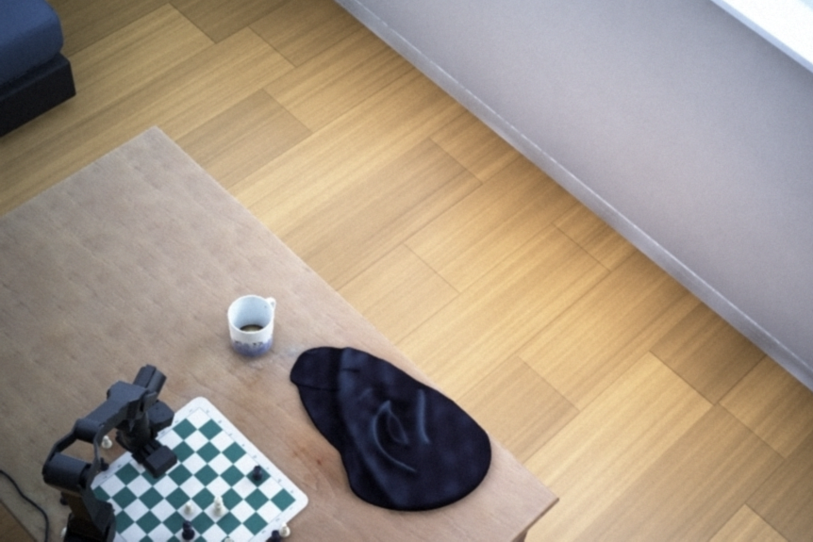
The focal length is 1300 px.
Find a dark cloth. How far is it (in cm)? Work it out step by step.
Location: (389, 426)
Edge pixels: (291, 381), (474, 489)
Apparent size = sqrt((474 - 291)**2 + (489 - 381)**2) = 212 px
Physical size ~ 47.8 cm
Depth = focal length * physical size / apparent size = 1300 * 47.8 / 212 = 293.1 cm
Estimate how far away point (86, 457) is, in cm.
275.0
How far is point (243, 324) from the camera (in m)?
2.969
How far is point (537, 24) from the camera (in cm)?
394.1
